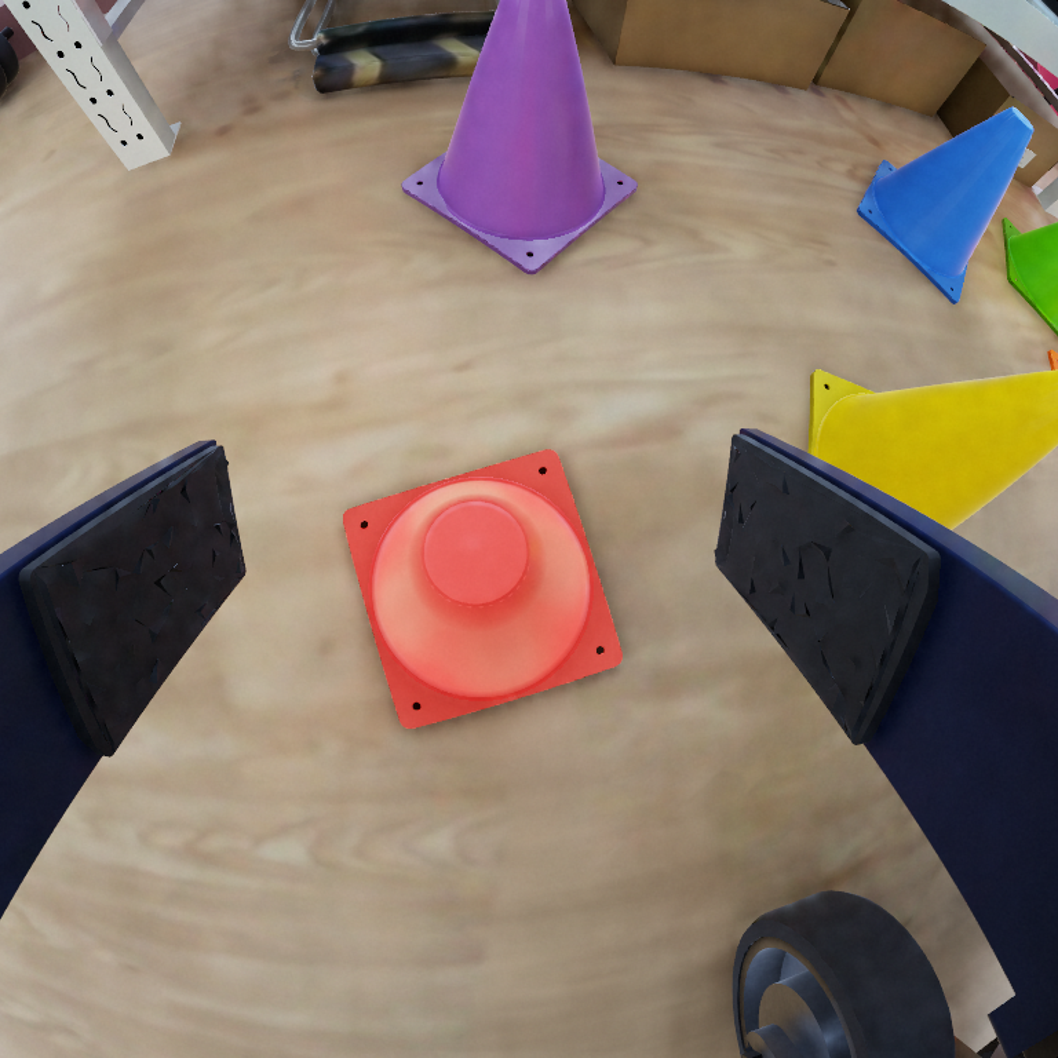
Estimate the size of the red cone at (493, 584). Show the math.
Physical size: about 12.8 cm
Edge pixels: (369, 622), (592, 555)
Size in the image = sqrt((592 - 369)^2 + (622 - 555)^2) = 233 px
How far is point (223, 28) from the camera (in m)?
0.409
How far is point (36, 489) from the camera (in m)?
0.317
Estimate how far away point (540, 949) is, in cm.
26.3
